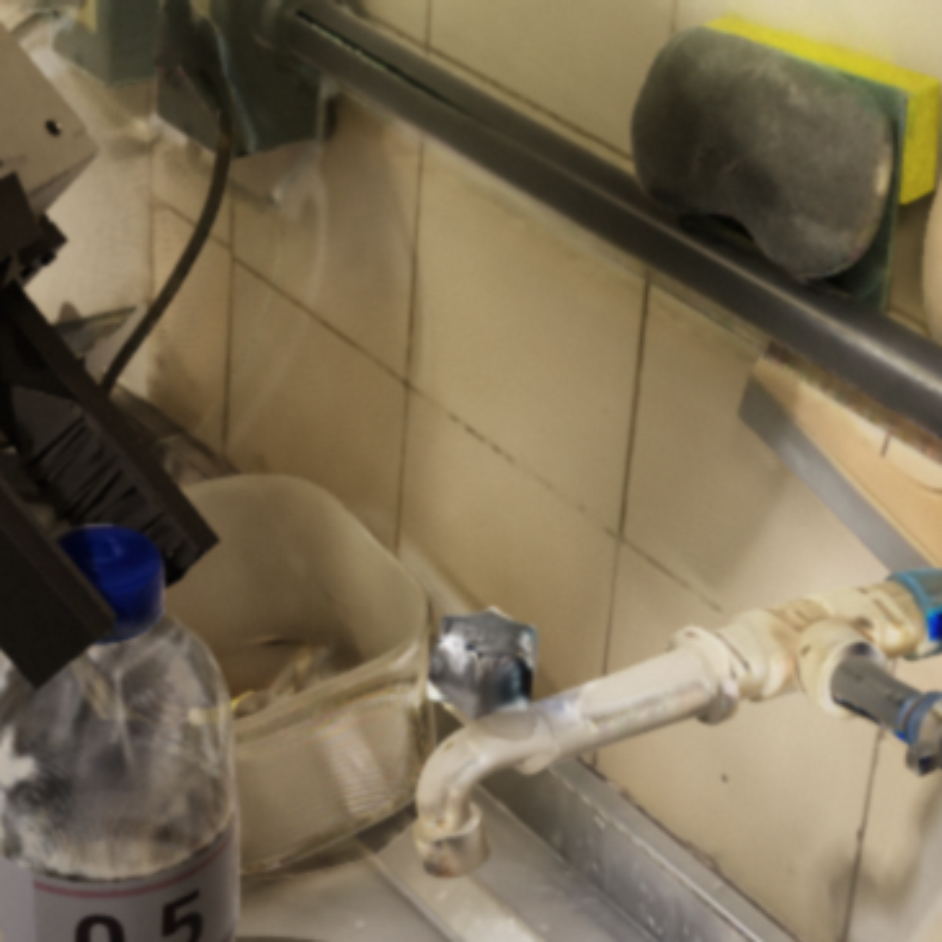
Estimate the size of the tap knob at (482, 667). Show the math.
Real span ≈ 3.3 cm
Edges: (474, 719), (493, 606)
Apparent span = √((493 − 474)² + (719 − 606)²) = 115 px
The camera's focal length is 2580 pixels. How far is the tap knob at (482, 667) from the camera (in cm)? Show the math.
Distance = focal length × real span ÷ apparent span = 2580 × 3.3 ÷ 115 = 74.0 cm
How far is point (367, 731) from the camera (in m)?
1.070
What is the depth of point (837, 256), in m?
0.832
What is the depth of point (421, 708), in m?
1.092
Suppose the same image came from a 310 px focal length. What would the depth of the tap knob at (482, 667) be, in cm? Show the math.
Distance = focal length × real span ÷ apparent span = 310 × 3.3 ÷ 115 = 8.9 cm
